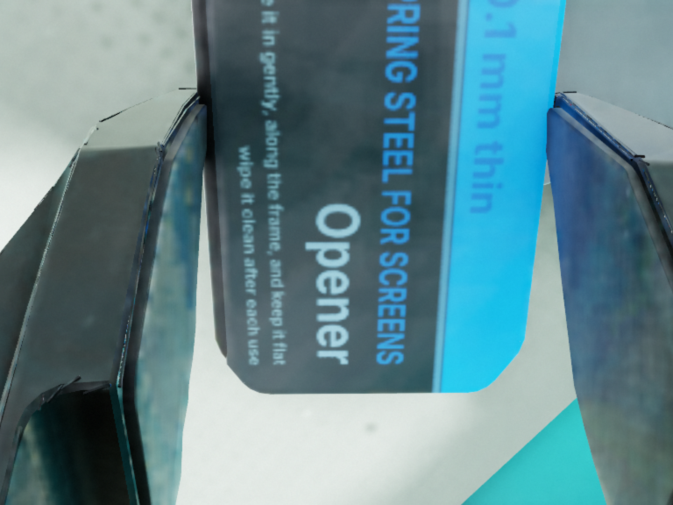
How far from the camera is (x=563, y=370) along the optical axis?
0.623 ft

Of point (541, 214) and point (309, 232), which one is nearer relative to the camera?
point (309, 232)

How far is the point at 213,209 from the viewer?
0.113 metres

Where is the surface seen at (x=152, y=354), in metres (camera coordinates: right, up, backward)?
(-0.013, -0.007, -0.070)

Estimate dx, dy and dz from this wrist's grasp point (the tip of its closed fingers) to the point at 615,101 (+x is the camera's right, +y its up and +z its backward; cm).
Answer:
(3.8, 0.7, -4.4)

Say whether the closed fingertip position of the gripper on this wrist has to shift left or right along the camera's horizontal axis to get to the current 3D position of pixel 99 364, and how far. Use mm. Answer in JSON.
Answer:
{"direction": "left", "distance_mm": 19}

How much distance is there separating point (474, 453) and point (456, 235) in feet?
0.318

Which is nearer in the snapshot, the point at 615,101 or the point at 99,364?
the point at 99,364

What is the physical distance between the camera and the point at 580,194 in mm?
95

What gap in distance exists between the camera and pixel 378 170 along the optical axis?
11.0 cm

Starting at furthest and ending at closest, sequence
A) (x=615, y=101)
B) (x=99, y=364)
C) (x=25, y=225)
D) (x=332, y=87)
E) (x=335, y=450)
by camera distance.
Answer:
(x=335, y=450) > (x=615, y=101) > (x=332, y=87) > (x=25, y=225) > (x=99, y=364)

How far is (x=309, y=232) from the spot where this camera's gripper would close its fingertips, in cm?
1.6

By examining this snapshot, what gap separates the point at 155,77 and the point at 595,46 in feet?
0.225

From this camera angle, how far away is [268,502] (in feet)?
0.680

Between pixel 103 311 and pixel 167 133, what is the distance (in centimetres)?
2.4

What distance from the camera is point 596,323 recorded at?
8.9 cm

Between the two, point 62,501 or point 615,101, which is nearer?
point 62,501

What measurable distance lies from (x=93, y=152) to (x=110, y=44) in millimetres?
84

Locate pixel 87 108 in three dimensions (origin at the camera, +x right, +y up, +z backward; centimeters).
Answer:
(-4.0, 2.3, -16.4)

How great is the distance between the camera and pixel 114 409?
0.206 ft

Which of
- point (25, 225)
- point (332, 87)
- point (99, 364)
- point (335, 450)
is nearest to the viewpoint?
point (99, 364)

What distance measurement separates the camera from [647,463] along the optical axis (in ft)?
0.248

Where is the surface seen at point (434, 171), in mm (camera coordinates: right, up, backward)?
(11, 9, -110)

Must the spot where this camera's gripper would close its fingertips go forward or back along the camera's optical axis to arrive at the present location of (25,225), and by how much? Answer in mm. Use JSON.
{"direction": "back", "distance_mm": 27}

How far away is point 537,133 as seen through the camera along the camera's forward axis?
0.108 m

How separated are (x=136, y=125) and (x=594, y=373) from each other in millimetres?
46

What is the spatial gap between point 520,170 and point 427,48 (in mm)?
18
